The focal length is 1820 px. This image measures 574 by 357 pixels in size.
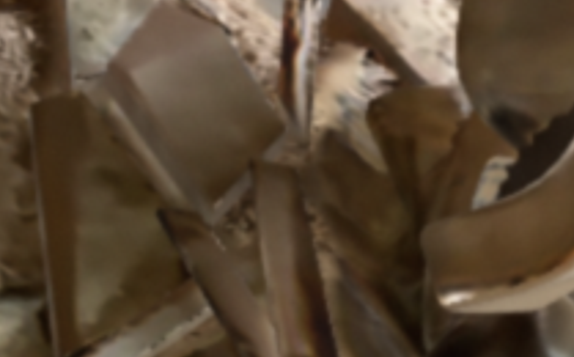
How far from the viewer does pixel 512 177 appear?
0.989 metres

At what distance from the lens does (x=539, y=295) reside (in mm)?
959

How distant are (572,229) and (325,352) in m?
0.180

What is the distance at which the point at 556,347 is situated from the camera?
1.031 metres

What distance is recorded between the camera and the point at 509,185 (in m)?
0.994

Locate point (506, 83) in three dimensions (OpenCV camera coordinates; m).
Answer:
(0.118, -0.051, 0.997)

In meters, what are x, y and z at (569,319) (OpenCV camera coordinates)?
(0.160, 0.080, 1.045)

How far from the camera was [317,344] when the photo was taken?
39.59 inches

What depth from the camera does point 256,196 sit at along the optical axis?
1.099m

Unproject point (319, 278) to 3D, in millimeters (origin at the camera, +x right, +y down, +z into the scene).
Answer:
(19, 58, 1051)

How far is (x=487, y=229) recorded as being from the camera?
3.027 ft

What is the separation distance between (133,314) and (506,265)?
25.8 cm

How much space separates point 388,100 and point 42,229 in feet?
0.861

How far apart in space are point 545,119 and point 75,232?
29.7cm

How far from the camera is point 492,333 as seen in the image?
3.445 ft

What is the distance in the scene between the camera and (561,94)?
3.202 ft
